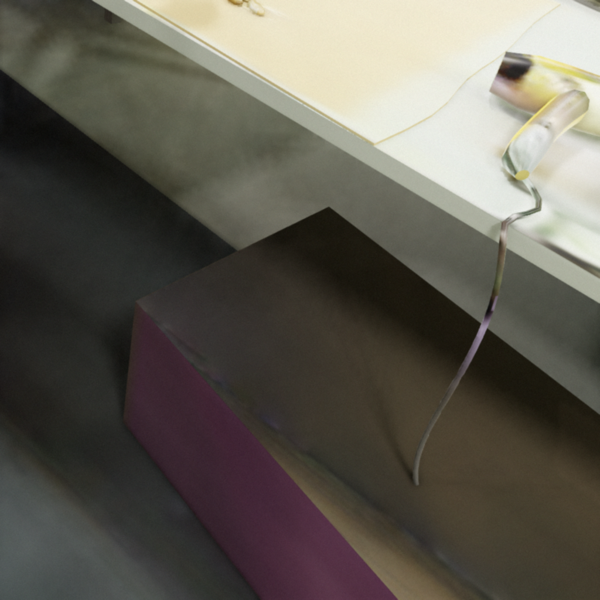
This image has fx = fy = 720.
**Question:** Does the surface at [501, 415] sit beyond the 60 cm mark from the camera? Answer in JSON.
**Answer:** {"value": true}

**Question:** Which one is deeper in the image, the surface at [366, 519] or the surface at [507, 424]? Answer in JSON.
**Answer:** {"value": "surface at [507, 424]"}

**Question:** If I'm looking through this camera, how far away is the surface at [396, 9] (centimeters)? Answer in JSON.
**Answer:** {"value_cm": 114.5}

